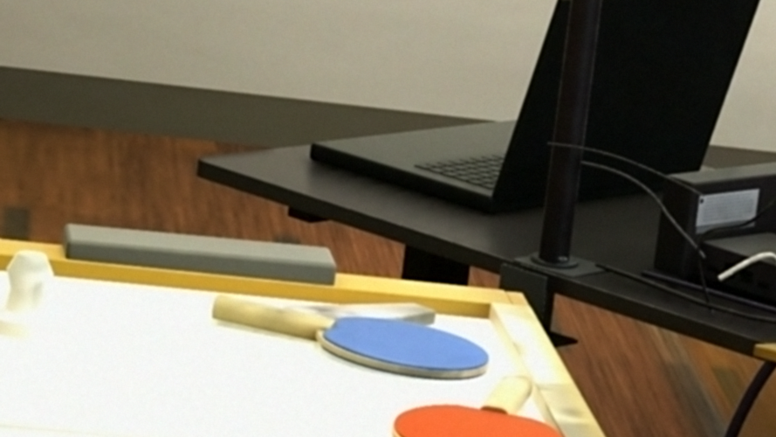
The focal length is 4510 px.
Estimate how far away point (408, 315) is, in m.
4.240
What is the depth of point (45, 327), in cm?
402.6
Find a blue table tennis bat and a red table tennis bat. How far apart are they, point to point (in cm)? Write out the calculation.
Blue table tennis bat: pixel (422, 343), depth ≈ 414.9 cm
Red table tennis bat: pixel (497, 435), depth ≈ 387.7 cm
Offset in the image plane ≈ 11.0 cm
Depth offset = 414.9 - 387.7 = 27.2 cm
Straight-line distance = √(offset in the image plane² + depth offset²) = √(11.0² + 27.2²) = 29.3 cm
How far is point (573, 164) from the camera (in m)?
4.621
